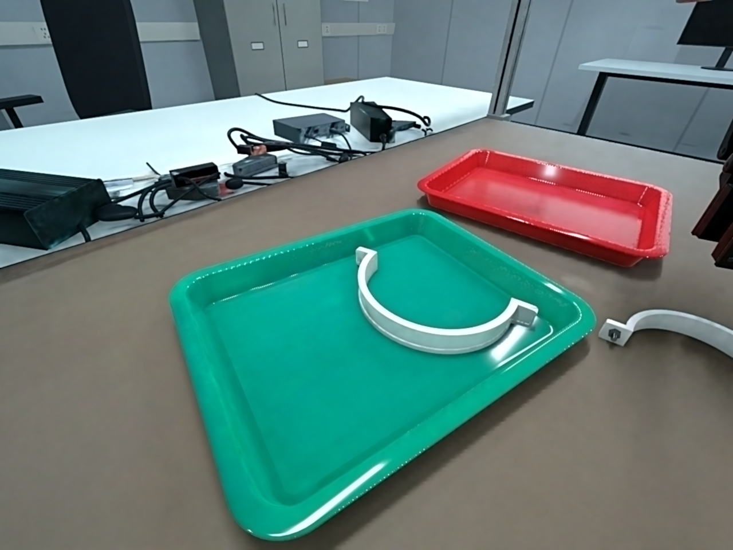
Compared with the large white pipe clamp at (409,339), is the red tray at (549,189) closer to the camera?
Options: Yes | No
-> No
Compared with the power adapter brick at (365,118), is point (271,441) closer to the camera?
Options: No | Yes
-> Yes
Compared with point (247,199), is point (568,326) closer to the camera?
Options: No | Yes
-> Yes
